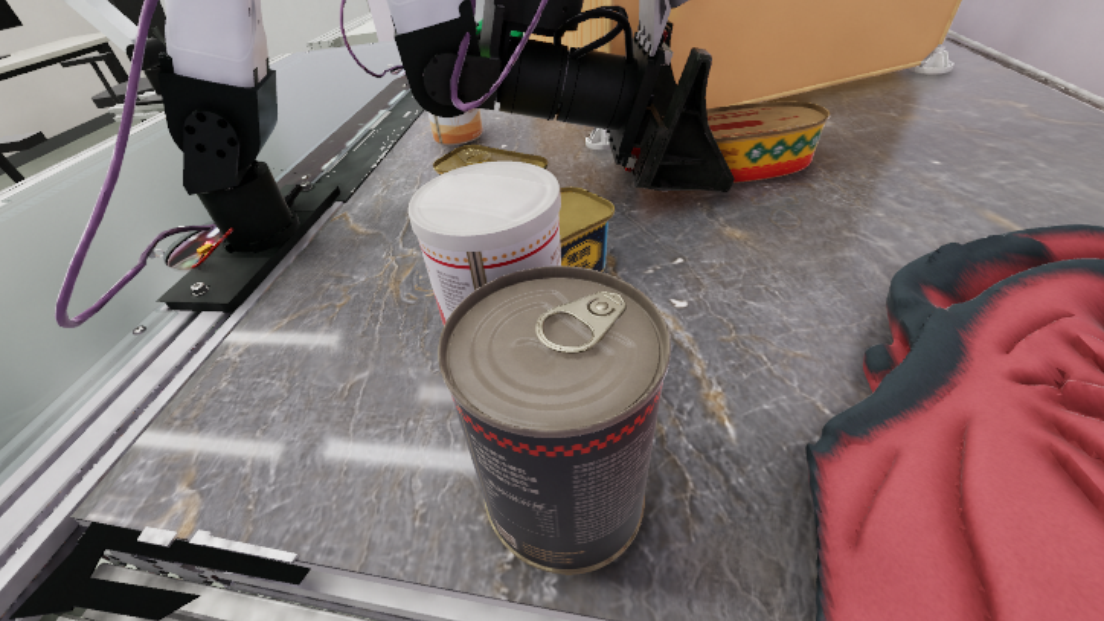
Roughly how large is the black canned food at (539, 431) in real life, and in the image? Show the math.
Real size ≈ 12.1 cm
Edges: (518, 558), (568, 267)
Size in pixels = √((568 - 518)² + (558 - 267)²) = 295 px
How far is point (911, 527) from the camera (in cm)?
15.8
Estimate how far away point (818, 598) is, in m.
0.159
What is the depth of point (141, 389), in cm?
30.3
